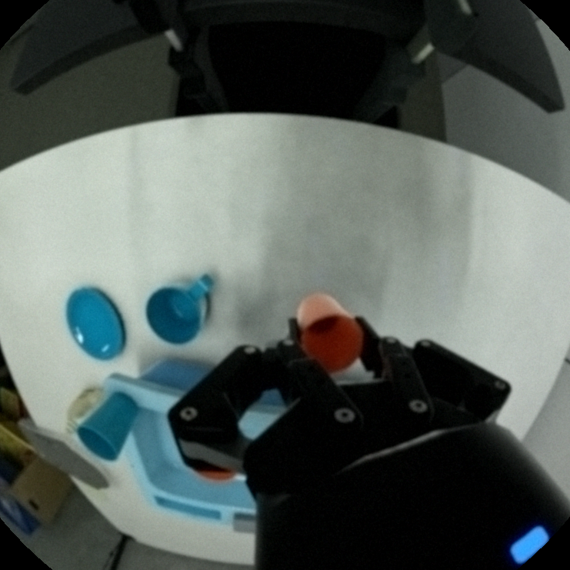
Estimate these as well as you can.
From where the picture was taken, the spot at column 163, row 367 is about 240 millimeters away.
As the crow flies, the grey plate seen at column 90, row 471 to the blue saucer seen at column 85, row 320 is 400 millimeters.
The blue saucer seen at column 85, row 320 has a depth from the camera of 251 millimeters.
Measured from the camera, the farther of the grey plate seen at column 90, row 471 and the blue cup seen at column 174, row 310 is the grey plate.
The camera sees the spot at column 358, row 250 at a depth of 242 millimeters.
